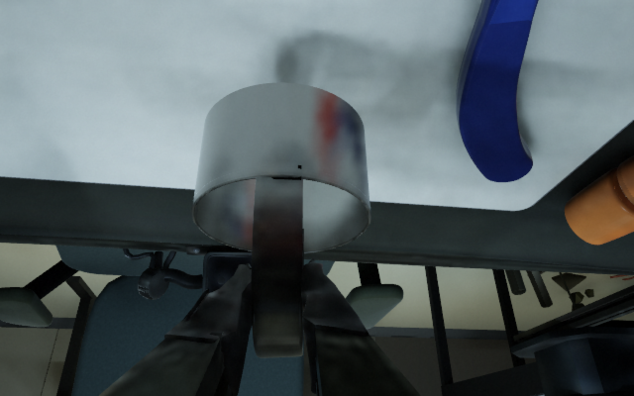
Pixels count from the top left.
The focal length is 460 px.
The segment joining the metal cylinder at (x=267, y=205) and the blue handled utensil at (x=493, y=107) has a length of 13.1 cm.
Depth-wise, pixel (x=550, y=352) exceeds pixel (x=261, y=279) by 50.0 cm.
The Euclidean distance from pixel (x=214, y=224) to pixel (x=550, y=352) measures 60.6 cm.
The z-distance from the camera to the blue handled utensil at (x=493, y=107) is 20.1 cm.
Pixel (x=344, y=323) lies at roughly 9.4 cm from the camera.
Depth-wise, pixel (x=8, y=43) exceeds the metal cylinder at (x=267, y=205) by 6.6 cm.
